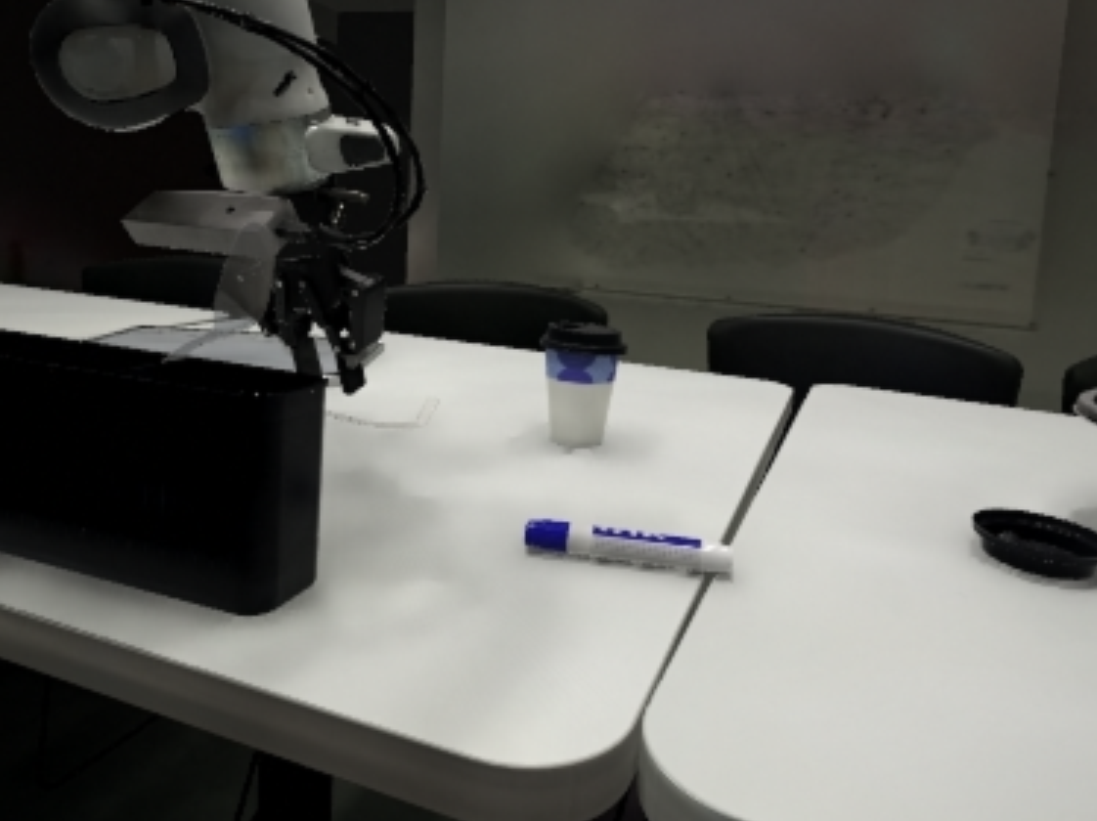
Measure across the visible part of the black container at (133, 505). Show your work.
Physical size ≈ 13.0 cm
Edge pixels: (90, 574), (123, 346)
Size in pixels = √((123 − 90)² + (574 − 346)²) = 230 px
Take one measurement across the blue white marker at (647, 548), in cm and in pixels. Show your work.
Physical size ≈ 9.7 cm
Edge pixels: (569, 538), (733, 559)
Size in pixels = √((733 − 569)² + (559 − 538)²) = 165 px
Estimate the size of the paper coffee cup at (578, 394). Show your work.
Physical size ≈ 8.6 cm
Edge pixels: (574, 447), (582, 355)
Size in pixels = √((582 − 574)² + (447 − 355)²) = 92 px
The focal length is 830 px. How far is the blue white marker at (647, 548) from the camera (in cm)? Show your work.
Depth = focal length × physical size ÷ size in pixels = 830 × 9.7 ÷ 165 = 48.8 cm
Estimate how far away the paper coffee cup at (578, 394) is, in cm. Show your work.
Depth = focal length × physical size ÷ size in pixels = 830 × 8.6 ÷ 92 = 77.6 cm
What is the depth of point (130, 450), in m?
0.417
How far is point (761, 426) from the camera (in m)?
0.879
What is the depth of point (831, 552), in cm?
54.3
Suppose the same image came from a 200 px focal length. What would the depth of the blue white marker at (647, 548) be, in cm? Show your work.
Depth = focal length × physical size ÷ size in pixels = 200 × 9.7 ÷ 165 = 11.8 cm
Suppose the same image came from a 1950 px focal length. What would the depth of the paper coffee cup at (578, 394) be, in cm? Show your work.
Depth = focal length × physical size ÷ size in pixels = 1950 × 8.6 ÷ 92 = 182.3 cm
